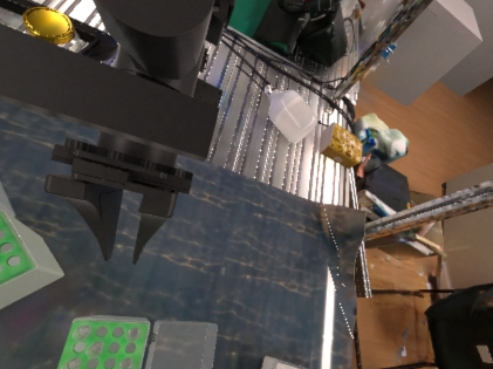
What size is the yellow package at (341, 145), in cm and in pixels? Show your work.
Physical span ≈ 13.6 cm
Edges: (321, 134), (361, 156)
Span in the image = √((361 - 321)² + (156 - 134)²) = 46 px
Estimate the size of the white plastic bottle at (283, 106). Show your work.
Physical span ≈ 17.2 cm
Edges: (265, 86), (308, 133)
Span in the image = √((308 - 265)² + (133 - 86)²) = 64 px
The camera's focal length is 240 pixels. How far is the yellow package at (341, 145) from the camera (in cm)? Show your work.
Depth = focal length · physical span / span in the image = 240 · 13.6 / 46 = 71.0 cm
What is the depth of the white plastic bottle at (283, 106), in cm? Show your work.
Depth = focal length · physical span / span in the image = 240 · 17.2 / 64 = 64.5 cm
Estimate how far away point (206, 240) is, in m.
0.509
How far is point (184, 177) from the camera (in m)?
0.173
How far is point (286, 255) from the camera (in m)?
0.575
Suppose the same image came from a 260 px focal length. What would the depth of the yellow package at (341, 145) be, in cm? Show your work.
Depth = focal length · physical span / span in the image = 260 · 13.6 / 46 = 76.9 cm
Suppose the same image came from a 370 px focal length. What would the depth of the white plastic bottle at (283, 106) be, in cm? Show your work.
Depth = focal length · physical span / span in the image = 370 · 17.2 / 64 = 99.4 cm
